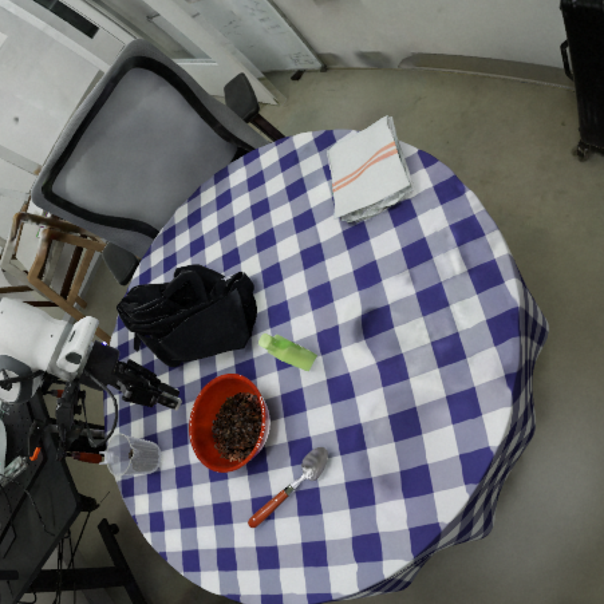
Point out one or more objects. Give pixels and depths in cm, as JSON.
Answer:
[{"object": "clear plastic measuring cup", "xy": [150, 458], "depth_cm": 80.8}]

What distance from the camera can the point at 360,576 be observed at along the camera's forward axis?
564 mm

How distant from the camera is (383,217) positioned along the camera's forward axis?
754mm

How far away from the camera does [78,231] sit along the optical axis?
1.928 meters

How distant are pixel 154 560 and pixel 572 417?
170.1 cm

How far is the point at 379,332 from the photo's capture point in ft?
2.261

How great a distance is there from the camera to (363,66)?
1973 millimetres

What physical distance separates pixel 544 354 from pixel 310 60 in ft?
5.654

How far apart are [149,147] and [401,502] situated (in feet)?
2.900

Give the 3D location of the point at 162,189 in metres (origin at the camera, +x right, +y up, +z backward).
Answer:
(-0.334, 0.283, -1.069)

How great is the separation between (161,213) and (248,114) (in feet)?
1.228

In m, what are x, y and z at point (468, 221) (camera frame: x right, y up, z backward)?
(0.256, 0.126, -0.670)

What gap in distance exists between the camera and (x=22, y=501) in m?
0.832

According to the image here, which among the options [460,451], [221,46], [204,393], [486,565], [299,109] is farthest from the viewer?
[299,109]

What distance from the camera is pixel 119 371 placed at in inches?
26.92

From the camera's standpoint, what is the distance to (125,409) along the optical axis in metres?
0.944

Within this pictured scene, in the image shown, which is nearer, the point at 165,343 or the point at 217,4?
the point at 165,343

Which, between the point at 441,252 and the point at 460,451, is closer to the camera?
the point at 460,451
